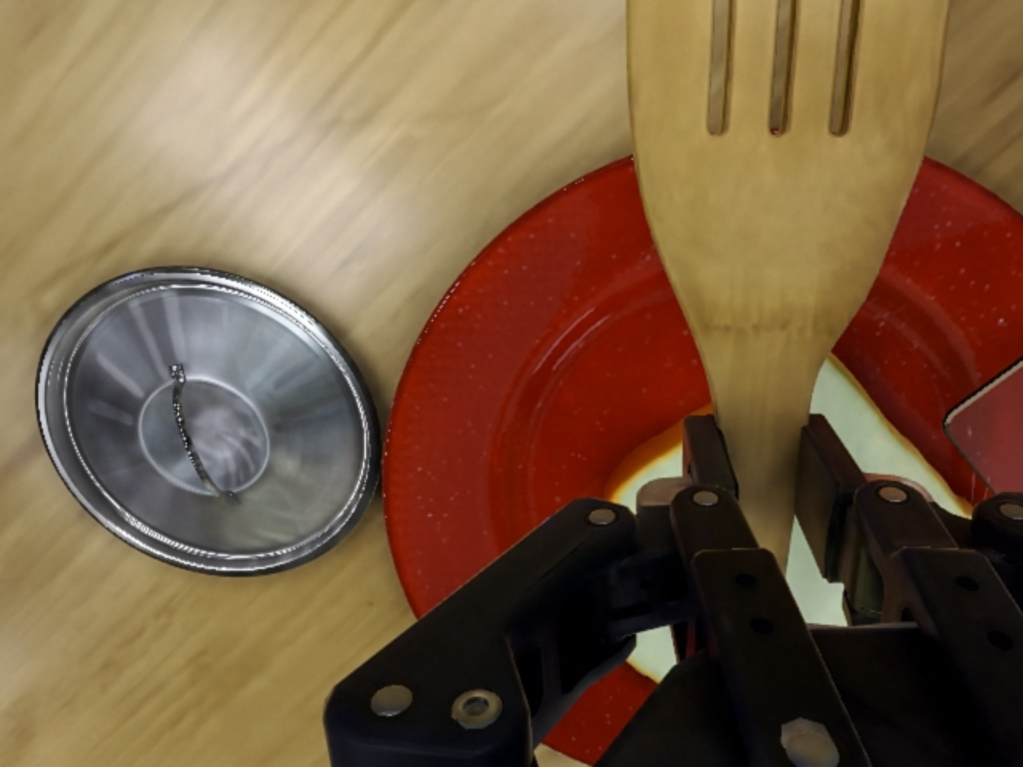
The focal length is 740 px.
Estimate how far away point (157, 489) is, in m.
0.275
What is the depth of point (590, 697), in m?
0.297
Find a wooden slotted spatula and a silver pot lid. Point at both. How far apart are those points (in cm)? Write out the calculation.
Wooden slotted spatula: pixel (742, 234), depth ≈ 15.0 cm
Silver pot lid: pixel (202, 435), depth ≈ 27.4 cm
Offset in the image plane ≈ 18.4 cm
Depth offset = 27.4 - 15.0 = 12.4 cm
Distance = sqrt(offset in the image plane^2 + depth offset^2) = sqrt(18.4^2 + 12.4^2) = 22.2 cm
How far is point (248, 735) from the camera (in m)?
0.325
